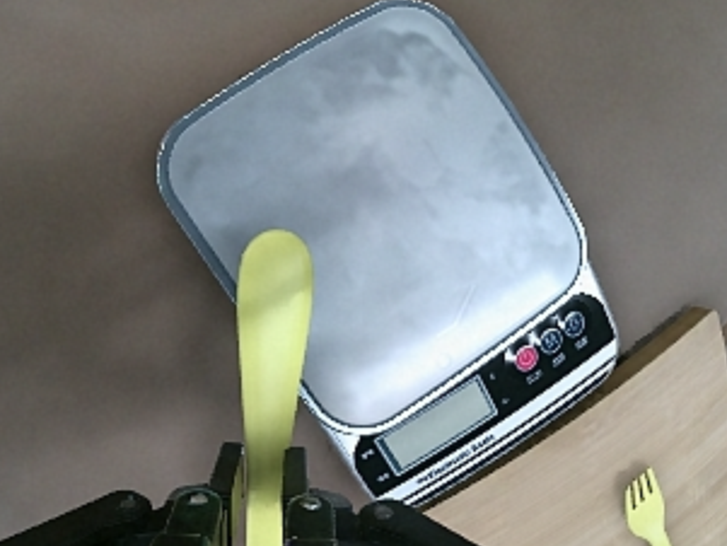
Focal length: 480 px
How far am I from the silver kitchen scale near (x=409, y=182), measured at the fingertips? A rough figure will do. Reply in plain English.
=> The gap between the jaw tips and the silver kitchen scale is about 12cm.
Would you say the yellow fork is left or right of the gripper? Reply in plain English.
=> To bring the tool in line with the yellow fork, nudge it right.
How deep is the yellow fork relative to the fingertips, in the gripper's pointing direction? A rough figure will do. Reply in plain English.
=> The along-axis distance from the fingertips to the yellow fork works out to 4cm.
